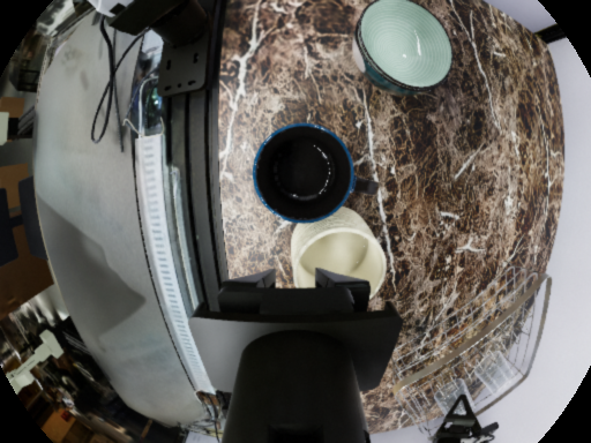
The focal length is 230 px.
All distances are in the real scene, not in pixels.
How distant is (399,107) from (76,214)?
570 millimetres

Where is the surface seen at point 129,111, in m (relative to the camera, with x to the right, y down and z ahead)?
(-0.239, -0.159, 0.238)

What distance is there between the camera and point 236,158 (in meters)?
0.267

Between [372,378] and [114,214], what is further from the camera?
[114,214]

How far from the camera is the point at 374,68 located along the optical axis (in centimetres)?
17.8

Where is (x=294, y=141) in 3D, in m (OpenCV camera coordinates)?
(-0.001, -0.092, 0.248)

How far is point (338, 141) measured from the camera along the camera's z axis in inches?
7.10

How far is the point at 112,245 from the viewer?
0.300m

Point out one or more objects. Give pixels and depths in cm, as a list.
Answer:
- metal wire dish rack (405, 381): 22.6 cm
- clear drinking glass (500, 370): 27.1 cm
- dark teal bowl (388, 88): 19.7 cm
- dark blue mug (319, 185): 26.3 cm

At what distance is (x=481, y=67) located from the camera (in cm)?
21.1

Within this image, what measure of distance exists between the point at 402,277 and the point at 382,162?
0.550 ft

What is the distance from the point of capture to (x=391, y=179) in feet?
0.873

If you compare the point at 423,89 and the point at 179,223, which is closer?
the point at 423,89

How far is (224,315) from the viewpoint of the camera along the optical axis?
0.093m

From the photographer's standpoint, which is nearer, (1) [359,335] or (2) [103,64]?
(1) [359,335]

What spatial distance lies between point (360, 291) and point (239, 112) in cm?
24.4

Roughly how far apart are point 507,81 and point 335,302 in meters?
0.456

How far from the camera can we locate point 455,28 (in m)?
0.197
